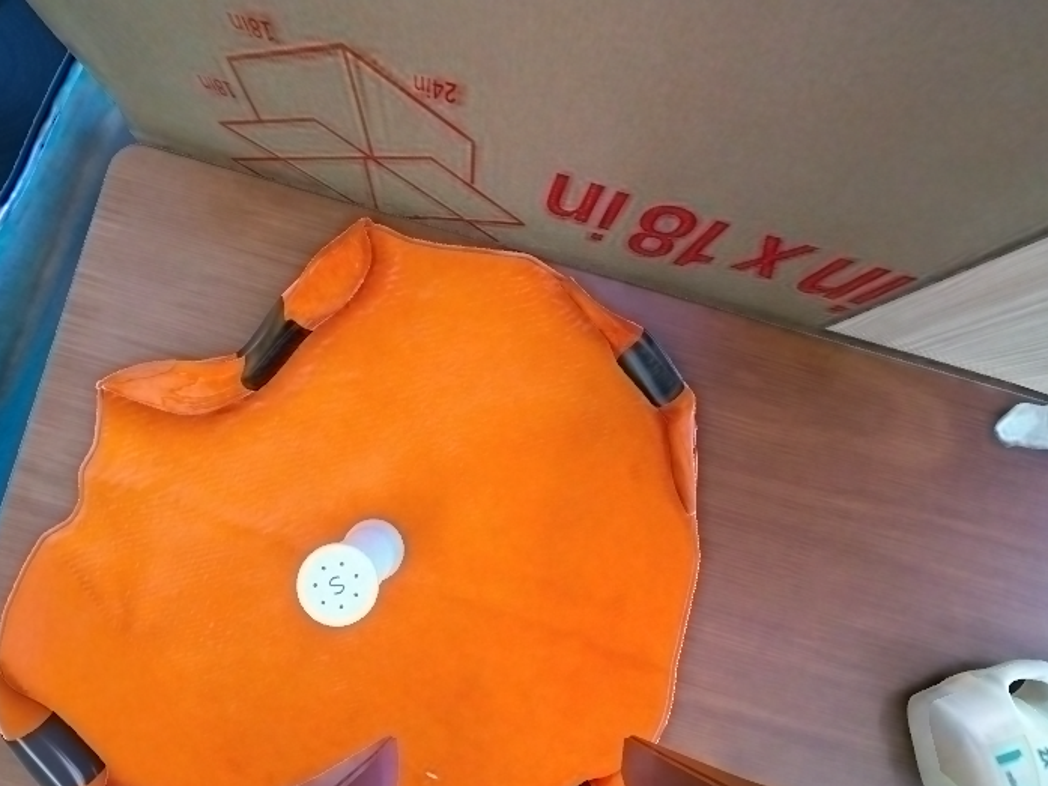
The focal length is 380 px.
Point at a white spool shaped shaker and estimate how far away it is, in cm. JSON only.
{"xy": [322, 589], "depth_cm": 13.7}
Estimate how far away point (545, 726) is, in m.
0.182
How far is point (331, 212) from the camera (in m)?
0.196
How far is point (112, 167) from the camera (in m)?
0.197
